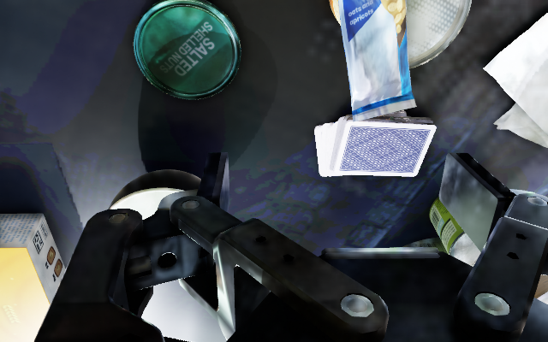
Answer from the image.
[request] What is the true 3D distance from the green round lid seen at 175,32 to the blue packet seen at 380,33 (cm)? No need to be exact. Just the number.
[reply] 16
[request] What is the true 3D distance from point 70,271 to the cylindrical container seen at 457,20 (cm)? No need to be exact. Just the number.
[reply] 29
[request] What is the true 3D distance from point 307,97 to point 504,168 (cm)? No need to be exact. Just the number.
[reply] 25
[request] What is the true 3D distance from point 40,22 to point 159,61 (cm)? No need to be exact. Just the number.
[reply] 9
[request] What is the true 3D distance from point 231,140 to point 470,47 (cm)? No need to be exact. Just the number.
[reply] 23
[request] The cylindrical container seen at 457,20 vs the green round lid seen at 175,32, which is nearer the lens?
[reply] cylindrical container
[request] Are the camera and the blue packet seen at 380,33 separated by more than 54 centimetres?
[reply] no
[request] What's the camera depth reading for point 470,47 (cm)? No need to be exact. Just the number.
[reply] 36
